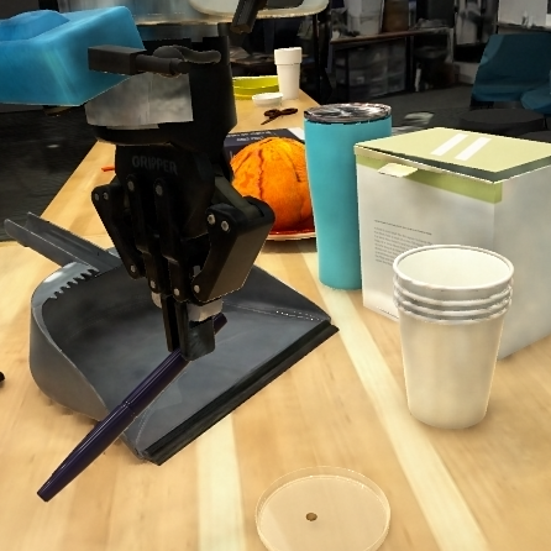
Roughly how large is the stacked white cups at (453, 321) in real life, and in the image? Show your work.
Real size ≈ 12.9 cm
Opposite edges: (453, 244), (453, 428)
Apparent size = 428 - 244 = 184 px
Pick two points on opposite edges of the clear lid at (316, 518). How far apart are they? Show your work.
Real size ≈ 7.8 cm
Opposite edges: (256, 518), (390, 518)
Apparent size = 390 - 256 = 134 px
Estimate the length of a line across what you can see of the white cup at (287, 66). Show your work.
Real size ≈ 15.1 cm
Opposite edges: (287, 48), (287, 99)
Apparent size = 99 - 48 = 51 px
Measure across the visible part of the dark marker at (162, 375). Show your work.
Real size ≈ 4.1 cm
Opposite edges: (129, 408), (181, 357)
Apparent size = √((181 - 129)² + (408 - 357)²) = 73 px
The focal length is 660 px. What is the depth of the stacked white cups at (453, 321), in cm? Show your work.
Depth = focal length × real size / apparent size = 660 × 12.9 / 184 = 46.3 cm
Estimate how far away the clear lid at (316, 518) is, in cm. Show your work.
Depth = focal length × real size / apparent size = 660 × 7.8 / 134 = 38.4 cm
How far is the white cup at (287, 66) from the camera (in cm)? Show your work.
Depth = focal length × real size / apparent size = 660 × 15.1 / 51 = 195.4 cm
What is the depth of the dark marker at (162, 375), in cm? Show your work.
Depth = focal length × real size / apparent size = 660 × 4.1 / 73 = 37.1 cm
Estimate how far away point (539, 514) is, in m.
0.380
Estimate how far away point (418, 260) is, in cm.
47.1
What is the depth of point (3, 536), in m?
0.389
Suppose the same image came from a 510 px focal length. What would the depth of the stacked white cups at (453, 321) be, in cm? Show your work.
Depth = focal length × real size / apparent size = 510 × 12.9 / 184 = 35.8 cm
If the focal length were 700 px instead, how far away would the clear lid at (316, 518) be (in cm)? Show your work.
Depth = focal length × real size / apparent size = 700 × 7.8 / 134 = 40.7 cm
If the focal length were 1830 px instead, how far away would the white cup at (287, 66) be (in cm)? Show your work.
Depth = focal length × real size / apparent size = 1830 × 15.1 / 51 = 541.8 cm
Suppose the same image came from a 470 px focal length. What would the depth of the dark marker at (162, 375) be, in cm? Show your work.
Depth = focal length × real size / apparent size = 470 × 4.1 / 73 = 26.4 cm
